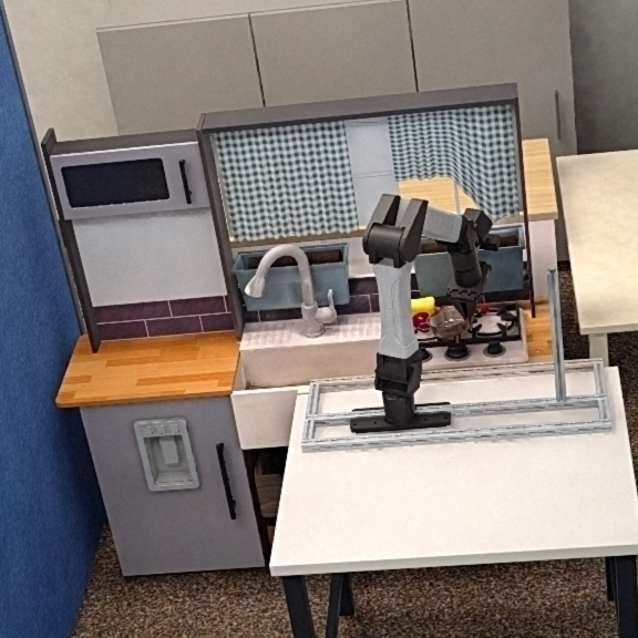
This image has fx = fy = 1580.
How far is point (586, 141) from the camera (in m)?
4.981
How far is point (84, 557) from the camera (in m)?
3.672
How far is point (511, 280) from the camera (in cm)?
349.2
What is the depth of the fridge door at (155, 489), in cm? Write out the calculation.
True size ≈ 34.1 cm
Edge pixels: (103, 500), (246, 471)
Size in the image = √((246 - 103)² + (500 - 471)²) = 146 px
Distance = focal length × true size / size in the image = 1580 × 34.1 / 146 = 369.0 cm
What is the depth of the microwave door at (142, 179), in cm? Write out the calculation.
True size ≈ 32.0 cm
Edge pixels: (56, 188), (203, 174)
Size in the image = √((203 - 56)² + (188 - 174)²) = 148 px
Distance = focal length × true size / size in the image = 1580 × 32.0 / 148 = 341.6 cm
